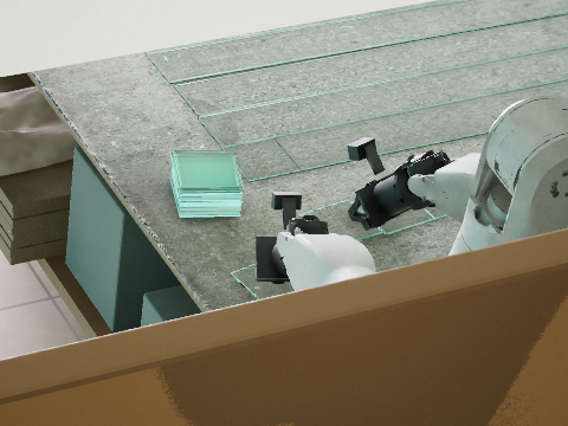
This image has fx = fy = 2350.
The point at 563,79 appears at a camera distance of 14.0 ft.
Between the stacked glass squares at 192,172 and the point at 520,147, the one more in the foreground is the point at 520,147.
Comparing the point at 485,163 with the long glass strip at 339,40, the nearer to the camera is the point at 485,163.
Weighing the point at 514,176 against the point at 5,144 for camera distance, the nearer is the point at 514,176.
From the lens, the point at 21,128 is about 14.7 ft away.
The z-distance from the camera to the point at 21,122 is 14.8 ft.
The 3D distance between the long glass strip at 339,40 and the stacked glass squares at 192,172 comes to 2.0 ft.
